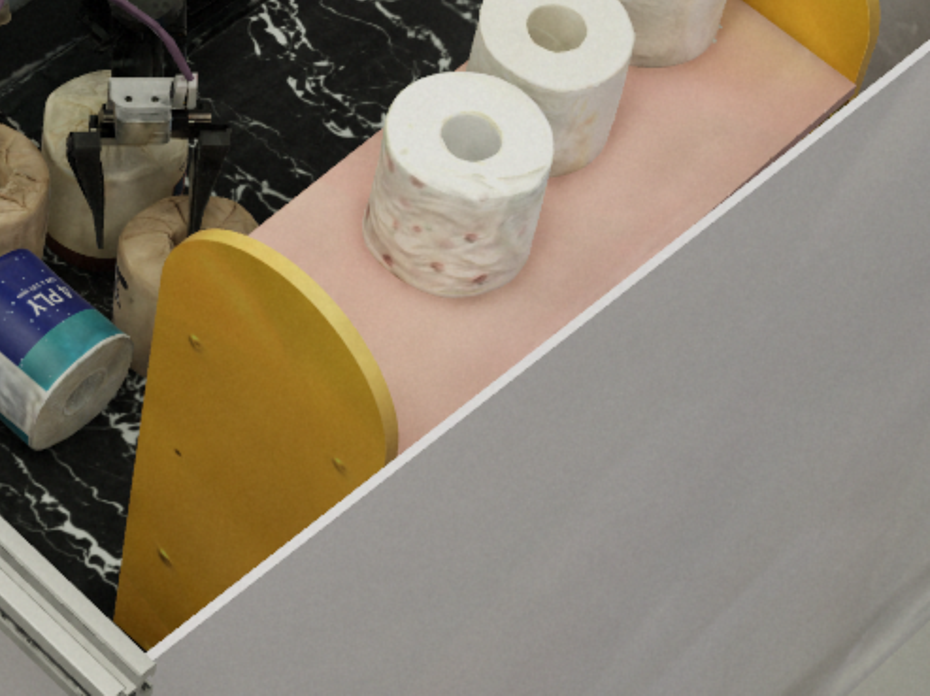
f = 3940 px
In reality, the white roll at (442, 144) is 0.4 feet wide.
